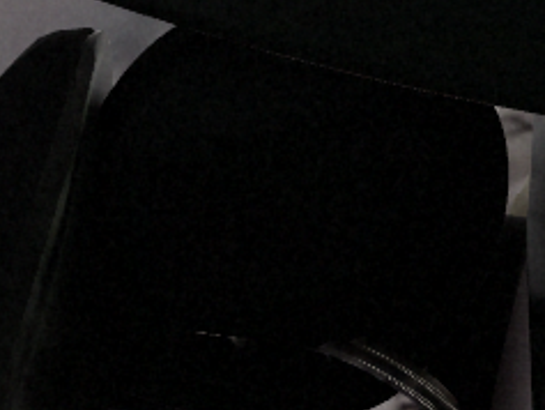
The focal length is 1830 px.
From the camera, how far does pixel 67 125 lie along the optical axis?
0.099 metres

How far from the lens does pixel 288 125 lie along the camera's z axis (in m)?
0.106

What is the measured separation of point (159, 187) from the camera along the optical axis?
10.7cm

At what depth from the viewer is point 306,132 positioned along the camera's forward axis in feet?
0.348

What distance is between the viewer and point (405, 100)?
106 millimetres

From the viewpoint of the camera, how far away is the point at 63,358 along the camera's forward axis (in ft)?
0.325
